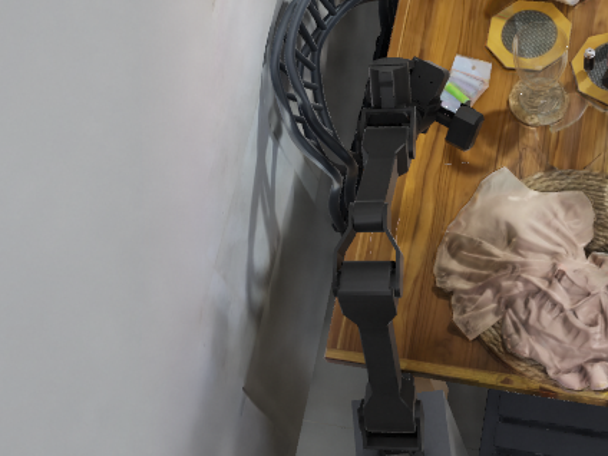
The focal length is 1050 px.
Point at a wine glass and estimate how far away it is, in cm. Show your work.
Pixel: (538, 40)
Endpoints: (514, 68), (564, 68)
Size in the image = 564 - 514 = 50 px
Actual size ≈ 7.5 cm
Distance = focal length · actual size / size in the image = 1050 · 7.5 / 50 = 157.5 cm
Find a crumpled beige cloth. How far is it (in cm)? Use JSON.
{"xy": [594, 339], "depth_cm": 149.7}
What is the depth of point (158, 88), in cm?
144.7
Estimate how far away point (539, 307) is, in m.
1.548
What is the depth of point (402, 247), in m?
1.683
